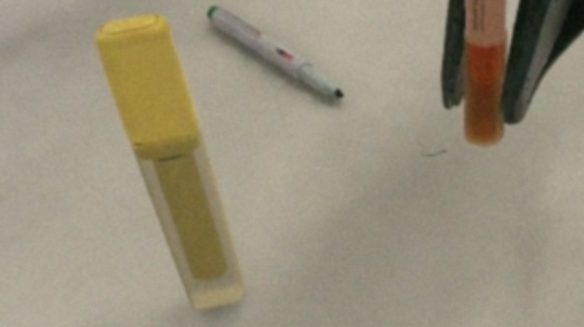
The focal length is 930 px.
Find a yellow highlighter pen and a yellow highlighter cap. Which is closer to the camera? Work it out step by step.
Yellow highlighter pen: at (195, 193), depth: about 32.6 cm
Yellow highlighter cap: at (140, 42), depth: about 28.7 cm
Comparison: 28.7 < 32.6
Closer: yellow highlighter cap
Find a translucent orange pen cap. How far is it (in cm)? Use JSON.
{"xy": [486, 97], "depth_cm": 27.5}
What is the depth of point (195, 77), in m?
0.505
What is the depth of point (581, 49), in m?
0.473
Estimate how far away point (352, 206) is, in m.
0.401
